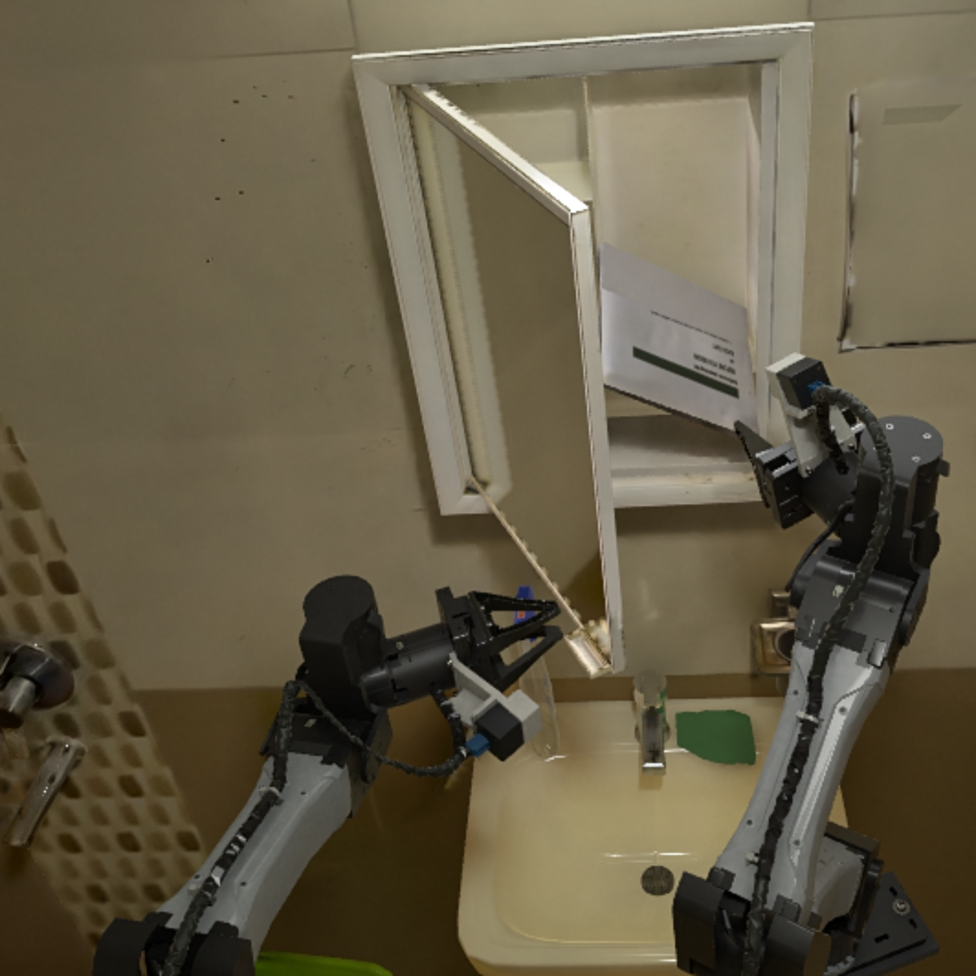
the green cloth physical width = 0.3 feet
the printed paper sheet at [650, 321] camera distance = 3.5 feet
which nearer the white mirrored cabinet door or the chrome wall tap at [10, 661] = The white mirrored cabinet door
